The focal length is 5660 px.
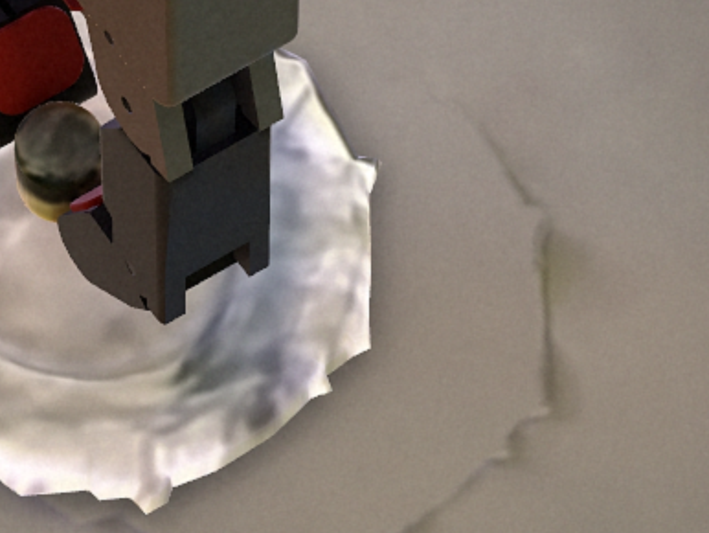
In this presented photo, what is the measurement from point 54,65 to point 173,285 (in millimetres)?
112

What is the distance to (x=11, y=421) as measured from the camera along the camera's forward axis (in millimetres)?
1844

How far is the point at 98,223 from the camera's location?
177.1cm

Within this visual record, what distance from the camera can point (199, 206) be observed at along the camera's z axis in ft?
5.608

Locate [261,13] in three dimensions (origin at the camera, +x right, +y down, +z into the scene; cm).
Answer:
(-2.7, -7.2, 161.9)

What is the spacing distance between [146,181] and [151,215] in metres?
0.017

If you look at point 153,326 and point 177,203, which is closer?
point 177,203

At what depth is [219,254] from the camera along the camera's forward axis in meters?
1.744

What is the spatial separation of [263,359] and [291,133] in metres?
0.088

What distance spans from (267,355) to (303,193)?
64 millimetres

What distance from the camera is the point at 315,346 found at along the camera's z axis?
6.095 ft

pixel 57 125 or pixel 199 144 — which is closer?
pixel 199 144

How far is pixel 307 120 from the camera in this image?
1.904 meters

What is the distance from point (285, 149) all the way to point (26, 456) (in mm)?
145

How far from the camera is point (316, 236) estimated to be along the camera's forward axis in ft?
6.171

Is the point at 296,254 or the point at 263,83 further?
the point at 296,254

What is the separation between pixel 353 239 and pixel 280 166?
1.51 inches

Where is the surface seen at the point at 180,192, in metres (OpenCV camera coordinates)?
(-0.052, -0.022, 1.694)

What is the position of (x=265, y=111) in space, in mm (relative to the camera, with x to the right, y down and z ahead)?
(-26, -46, 1682)

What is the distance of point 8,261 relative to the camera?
1.883m

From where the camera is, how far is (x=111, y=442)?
1.840 m
